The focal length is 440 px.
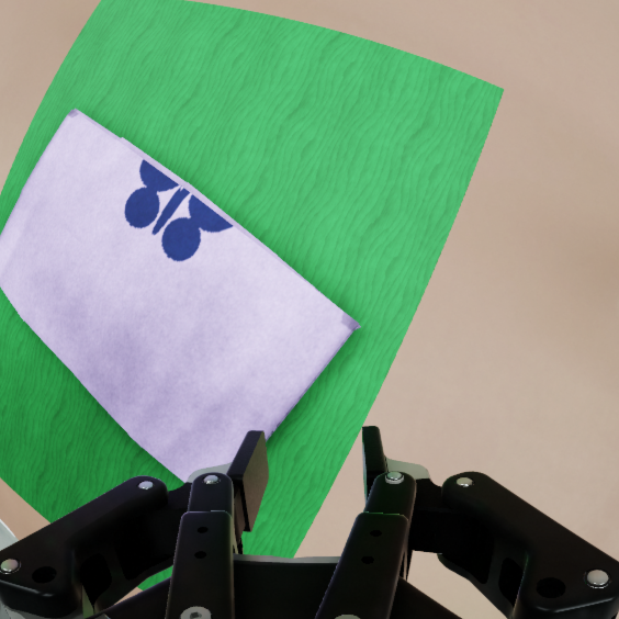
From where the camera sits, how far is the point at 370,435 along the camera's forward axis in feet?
0.479

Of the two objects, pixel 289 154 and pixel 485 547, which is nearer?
pixel 485 547

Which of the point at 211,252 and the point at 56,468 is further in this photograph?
the point at 56,468

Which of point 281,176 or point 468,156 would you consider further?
point 281,176

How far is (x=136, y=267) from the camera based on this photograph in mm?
272

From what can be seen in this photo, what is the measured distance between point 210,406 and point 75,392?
0.122 meters

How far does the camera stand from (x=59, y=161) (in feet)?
0.943

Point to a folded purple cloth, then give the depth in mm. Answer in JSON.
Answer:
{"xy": [141, 337], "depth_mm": 270}

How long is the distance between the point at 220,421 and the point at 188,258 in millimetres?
103

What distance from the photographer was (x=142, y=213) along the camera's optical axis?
27.2 centimetres

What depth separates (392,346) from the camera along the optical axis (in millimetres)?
255

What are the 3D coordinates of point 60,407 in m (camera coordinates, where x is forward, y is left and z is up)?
(0.300, 0.195, -0.079)

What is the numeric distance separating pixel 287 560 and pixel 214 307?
191mm

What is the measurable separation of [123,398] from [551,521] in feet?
0.867

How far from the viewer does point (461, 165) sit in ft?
0.809

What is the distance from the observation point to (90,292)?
0.279m

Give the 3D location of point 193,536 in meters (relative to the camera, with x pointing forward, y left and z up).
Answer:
(0.084, 0.025, -0.049)

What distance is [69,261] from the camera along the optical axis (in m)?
0.281
